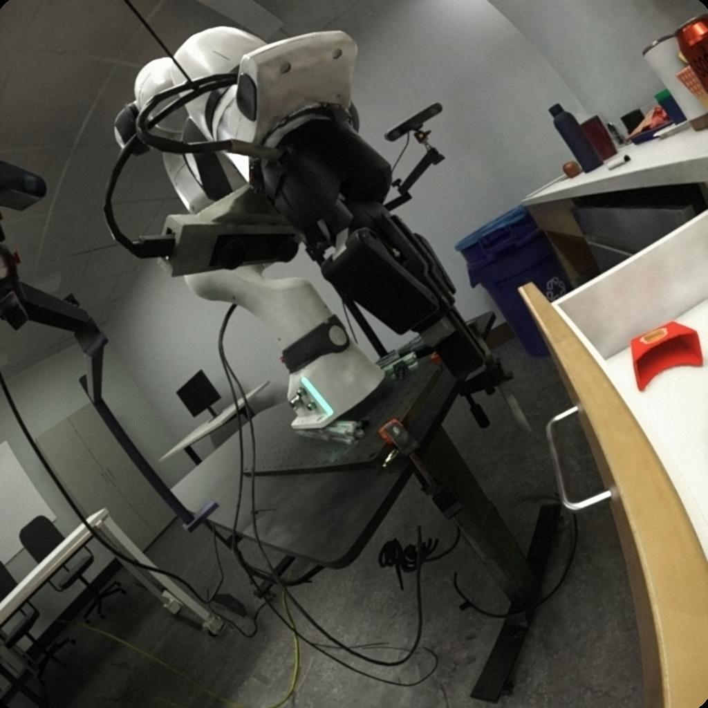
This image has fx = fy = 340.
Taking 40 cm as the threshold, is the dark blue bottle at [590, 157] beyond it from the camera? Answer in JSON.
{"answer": true}
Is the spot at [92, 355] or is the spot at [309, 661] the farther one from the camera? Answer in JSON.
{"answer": "spot at [309, 661]"}
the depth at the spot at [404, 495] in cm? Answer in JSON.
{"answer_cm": 156}
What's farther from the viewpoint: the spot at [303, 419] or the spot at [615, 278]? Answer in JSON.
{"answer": "spot at [303, 419]"}
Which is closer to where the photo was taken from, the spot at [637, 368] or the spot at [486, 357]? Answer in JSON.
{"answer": "spot at [637, 368]"}
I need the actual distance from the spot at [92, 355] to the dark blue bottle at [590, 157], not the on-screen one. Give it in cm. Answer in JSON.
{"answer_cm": 118}
